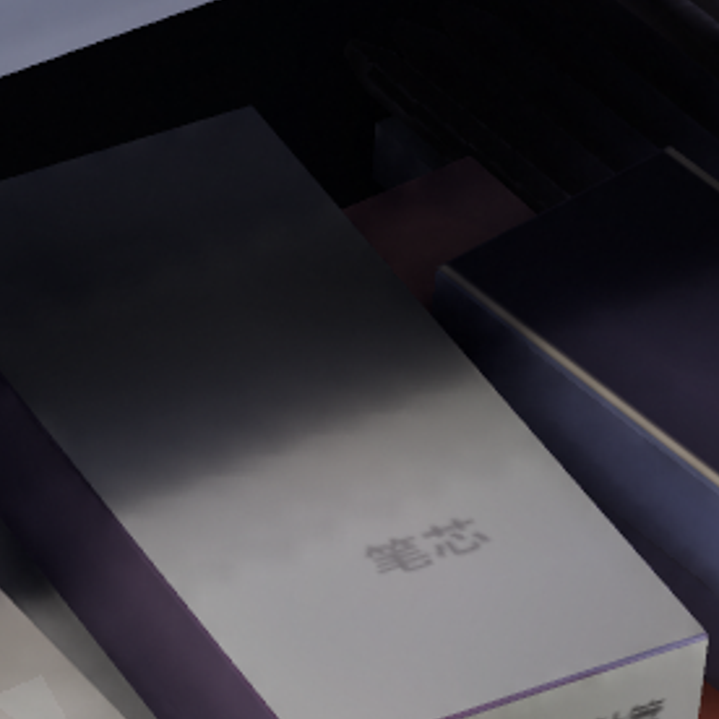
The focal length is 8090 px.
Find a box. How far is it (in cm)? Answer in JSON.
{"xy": [483, 608], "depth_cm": 122.4}
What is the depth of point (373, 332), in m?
1.275
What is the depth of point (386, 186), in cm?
139.6
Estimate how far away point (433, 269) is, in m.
1.341
